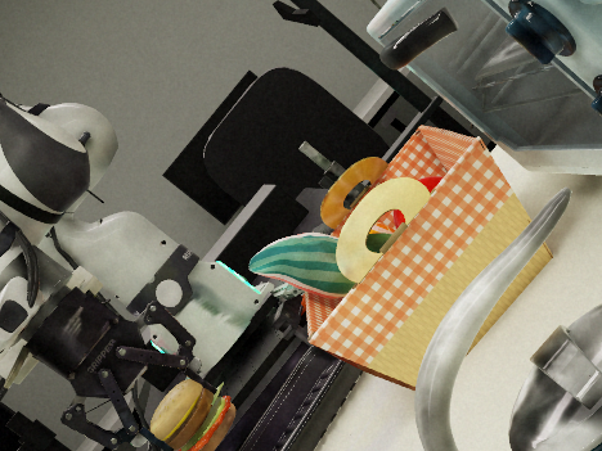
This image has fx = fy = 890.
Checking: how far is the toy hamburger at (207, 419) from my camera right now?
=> Approximately 86.0 cm
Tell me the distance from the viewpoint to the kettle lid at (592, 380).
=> Approximately 27.4 cm
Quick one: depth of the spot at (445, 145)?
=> Approximately 74.1 cm
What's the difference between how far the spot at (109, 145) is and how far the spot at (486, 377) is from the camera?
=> Approximately 61.7 cm
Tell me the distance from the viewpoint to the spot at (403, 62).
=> Approximately 53.5 cm
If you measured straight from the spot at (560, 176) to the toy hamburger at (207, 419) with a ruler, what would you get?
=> Approximately 40.1 cm
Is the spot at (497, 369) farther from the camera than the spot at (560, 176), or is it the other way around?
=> The spot at (560, 176)
